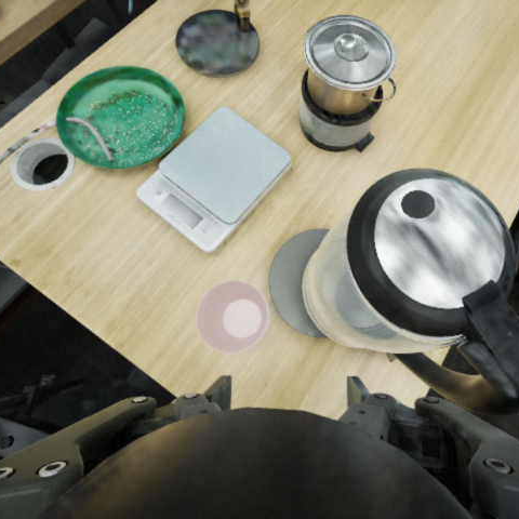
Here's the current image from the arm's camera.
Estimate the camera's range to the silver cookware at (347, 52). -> 13.9 in
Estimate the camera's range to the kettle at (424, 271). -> 6.9 in
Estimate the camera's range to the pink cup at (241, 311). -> 14.6 in
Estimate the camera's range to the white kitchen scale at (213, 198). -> 15.8 in
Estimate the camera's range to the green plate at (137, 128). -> 17.6 in
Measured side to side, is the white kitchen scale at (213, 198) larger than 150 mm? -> Yes
